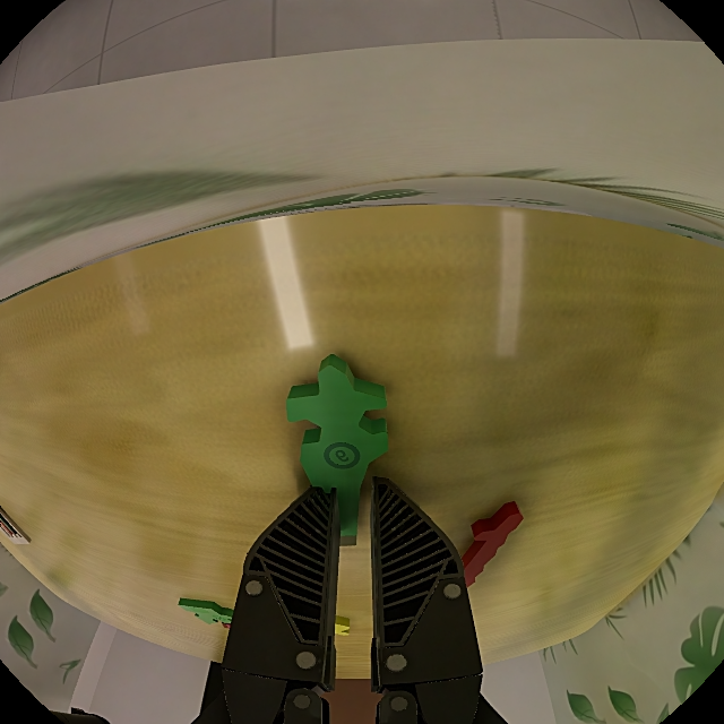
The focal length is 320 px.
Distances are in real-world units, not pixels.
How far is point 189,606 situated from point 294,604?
203 millimetres

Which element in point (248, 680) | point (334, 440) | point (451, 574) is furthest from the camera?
point (334, 440)

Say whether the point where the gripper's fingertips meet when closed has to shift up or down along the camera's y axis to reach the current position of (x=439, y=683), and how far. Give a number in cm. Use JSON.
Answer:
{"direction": "down", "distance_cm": 1.9}

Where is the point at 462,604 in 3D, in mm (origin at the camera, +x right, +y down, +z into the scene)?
(25, 62, 63)

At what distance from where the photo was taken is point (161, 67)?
50.9 centimetres

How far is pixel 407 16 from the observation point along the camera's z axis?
0.481m

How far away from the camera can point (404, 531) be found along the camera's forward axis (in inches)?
3.52

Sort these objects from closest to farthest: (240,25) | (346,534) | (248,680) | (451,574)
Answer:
(248,680) → (451,574) → (346,534) → (240,25)

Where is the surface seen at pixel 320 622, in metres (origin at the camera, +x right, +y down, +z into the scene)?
(-0.010, 0.063, 0.060)

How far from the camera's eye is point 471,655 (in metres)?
0.050

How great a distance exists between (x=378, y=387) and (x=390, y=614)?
63 mm

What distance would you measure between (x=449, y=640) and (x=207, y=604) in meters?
0.215

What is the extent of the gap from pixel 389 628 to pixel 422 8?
1.082m

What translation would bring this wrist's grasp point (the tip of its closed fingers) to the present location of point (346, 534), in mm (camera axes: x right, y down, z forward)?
(2, 17, 2)

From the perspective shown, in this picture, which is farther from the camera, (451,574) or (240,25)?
(240,25)

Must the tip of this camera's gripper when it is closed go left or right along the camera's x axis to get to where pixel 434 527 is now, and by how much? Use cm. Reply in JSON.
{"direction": "right", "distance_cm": 3.0}

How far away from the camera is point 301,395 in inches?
3.44

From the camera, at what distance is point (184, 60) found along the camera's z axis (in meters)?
0.511

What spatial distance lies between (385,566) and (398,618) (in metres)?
0.016

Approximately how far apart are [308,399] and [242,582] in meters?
0.055

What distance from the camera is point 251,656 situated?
0.162 feet

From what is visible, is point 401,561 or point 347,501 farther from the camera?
point 347,501

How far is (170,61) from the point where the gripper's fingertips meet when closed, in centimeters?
111.2

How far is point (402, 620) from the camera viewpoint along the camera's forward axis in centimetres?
6.0

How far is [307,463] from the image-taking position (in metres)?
0.097

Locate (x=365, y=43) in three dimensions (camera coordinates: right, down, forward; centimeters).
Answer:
(1.0, -79.7, 52.7)

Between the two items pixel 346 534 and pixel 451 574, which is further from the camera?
pixel 346 534
